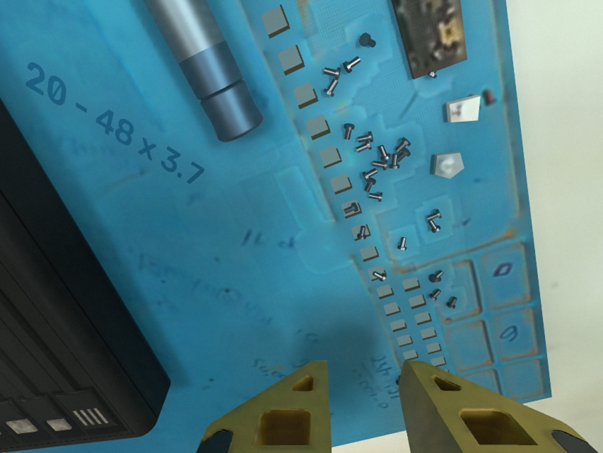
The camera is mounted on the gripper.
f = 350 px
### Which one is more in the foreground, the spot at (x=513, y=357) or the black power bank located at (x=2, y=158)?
The black power bank located at (x=2, y=158).

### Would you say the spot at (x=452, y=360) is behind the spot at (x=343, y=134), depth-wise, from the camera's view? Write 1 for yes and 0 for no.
1

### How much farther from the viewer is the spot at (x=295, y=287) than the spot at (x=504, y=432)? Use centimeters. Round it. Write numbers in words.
Four centimetres.

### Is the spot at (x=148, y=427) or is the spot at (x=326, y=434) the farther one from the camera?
The spot at (x=148, y=427).

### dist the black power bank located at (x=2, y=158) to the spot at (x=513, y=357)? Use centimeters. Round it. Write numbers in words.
Seventeen centimetres.

